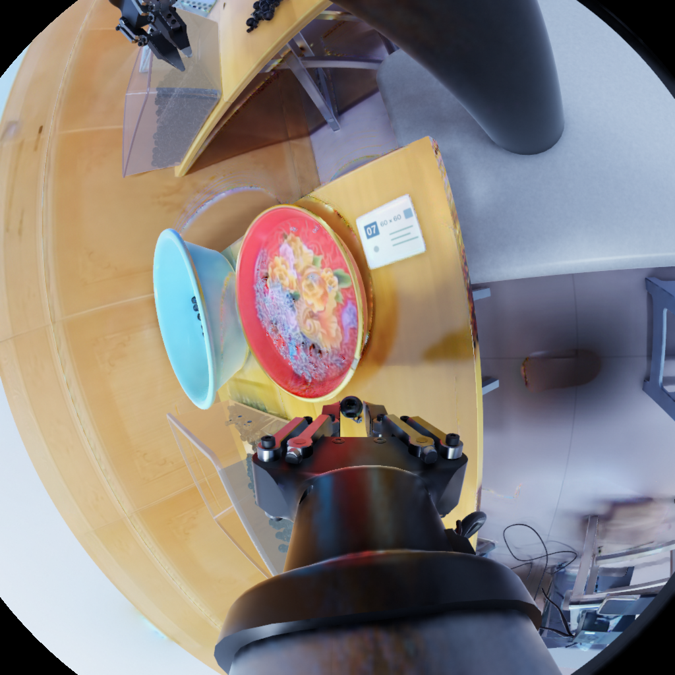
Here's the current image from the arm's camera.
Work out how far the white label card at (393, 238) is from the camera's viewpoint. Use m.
Its depth is about 0.232 m.
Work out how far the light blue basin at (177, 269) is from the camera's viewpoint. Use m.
Its depth is about 0.509 m.
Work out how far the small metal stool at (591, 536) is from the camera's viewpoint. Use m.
Its depth is about 0.435 m.
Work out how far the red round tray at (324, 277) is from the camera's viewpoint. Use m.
Its depth is about 0.299 m.
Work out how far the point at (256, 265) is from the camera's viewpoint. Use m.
Its depth is about 0.378 m.
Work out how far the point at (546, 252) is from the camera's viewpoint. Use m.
Its depth is about 0.324 m.
